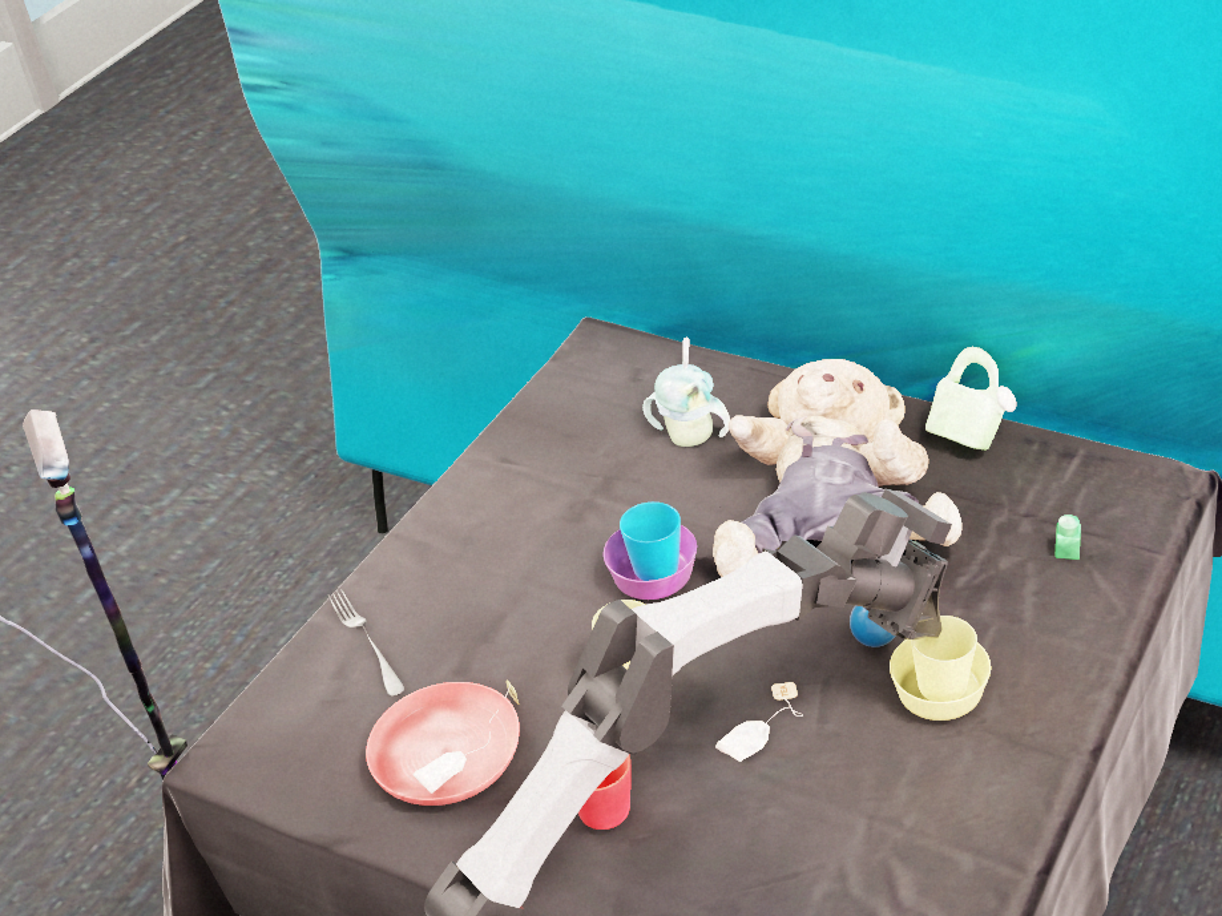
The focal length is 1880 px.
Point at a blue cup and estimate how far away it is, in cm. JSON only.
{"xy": [662, 531], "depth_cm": 241.2}
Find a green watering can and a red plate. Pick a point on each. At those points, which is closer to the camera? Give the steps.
Green watering can: pixel (950, 419), depth ≈ 253.7 cm
Red plate: pixel (427, 711), depth ≈ 225.3 cm
Depths: 225.3 < 253.7
Closer: red plate
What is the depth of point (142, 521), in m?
3.398
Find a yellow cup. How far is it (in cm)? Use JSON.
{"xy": [938, 664], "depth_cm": 214.1}
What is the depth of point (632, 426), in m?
2.647
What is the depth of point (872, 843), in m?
2.082
